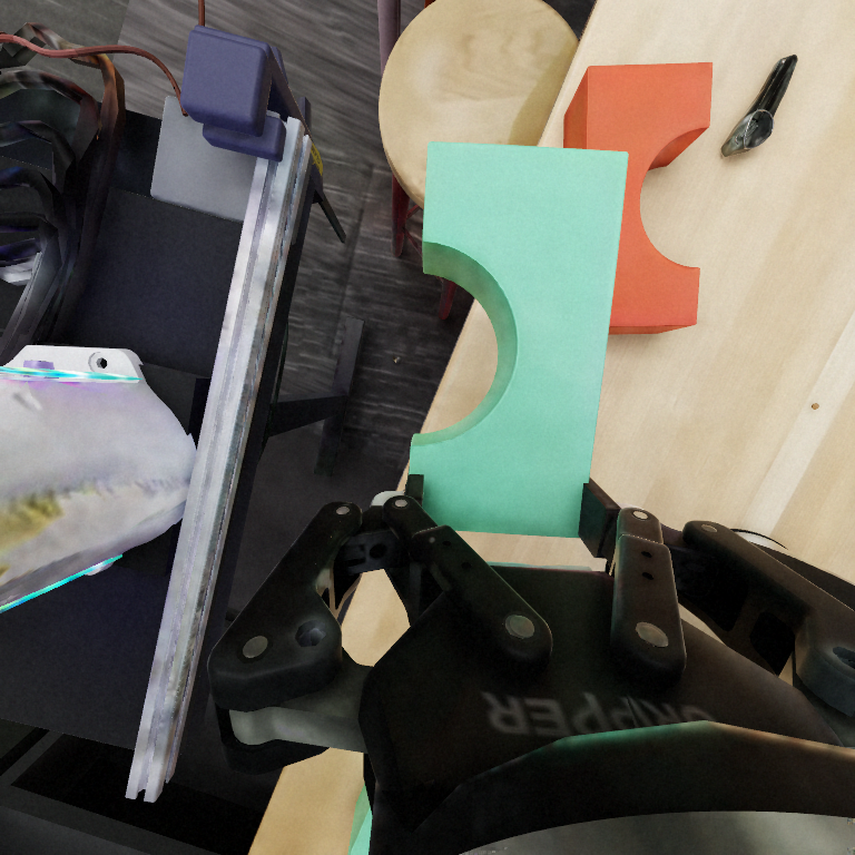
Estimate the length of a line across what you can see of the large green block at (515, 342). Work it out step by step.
Actual size ≈ 15.0 cm
Opposite edges: (504, 534), (528, 146)
Size in the image = sqrt((528 - 504)^2 + (534 - 146)^2) = 389 px
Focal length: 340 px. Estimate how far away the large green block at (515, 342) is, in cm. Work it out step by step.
Distance from the camera = focal length * actual size / size in the image = 340 * 15.0 / 389 = 13.1 cm
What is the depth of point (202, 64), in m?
0.211
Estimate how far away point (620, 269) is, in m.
0.212
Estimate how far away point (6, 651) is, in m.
0.316
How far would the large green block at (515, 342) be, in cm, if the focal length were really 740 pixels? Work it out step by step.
Distance from the camera = focal length * actual size / size in the image = 740 * 15.0 / 389 = 28.5 cm
